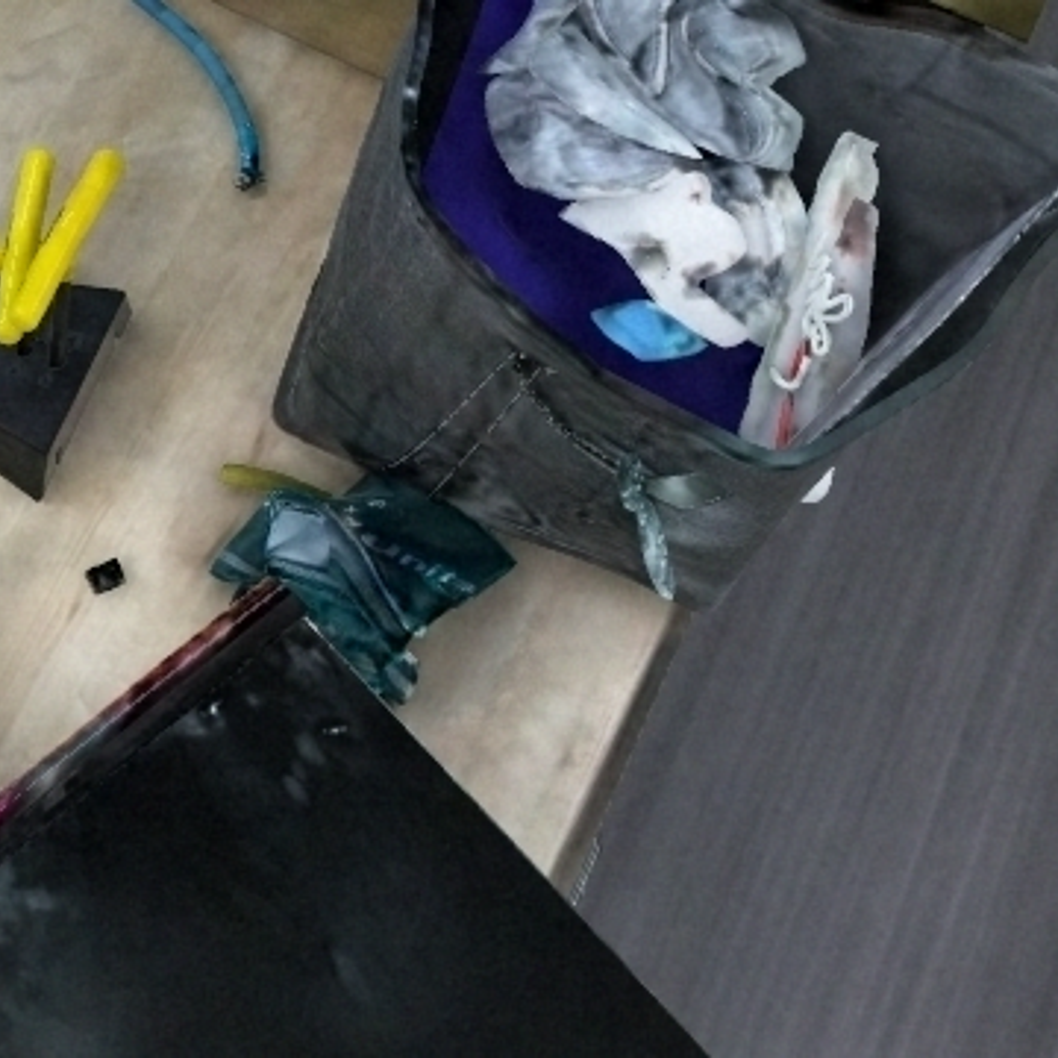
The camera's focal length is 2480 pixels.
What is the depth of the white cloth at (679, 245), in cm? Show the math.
True size ~ 6.2 cm
Opposite edges: (643, 286), (715, 206)
Size in pixels = sqrt((715 - 643)**2 + (286 - 206)**2) = 108 px
Distance from the camera = focal length * true size / size in pixels = 2480 * 6.2 / 108 = 142.4 cm
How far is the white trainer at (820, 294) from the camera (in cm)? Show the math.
True size ~ 5.3 cm
Opposite edges: (787, 283), (869, 310)
Size in pixels = sqrt((869 - 787)**2 + (310 - 283)**2) = 86 px
Distance from the camera = focal length * true size / size in pixels = 2480 * 5.3 / 86 = 152.8 cm
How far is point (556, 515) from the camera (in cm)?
151.9
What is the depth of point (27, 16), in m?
1.755
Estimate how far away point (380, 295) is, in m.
1.452
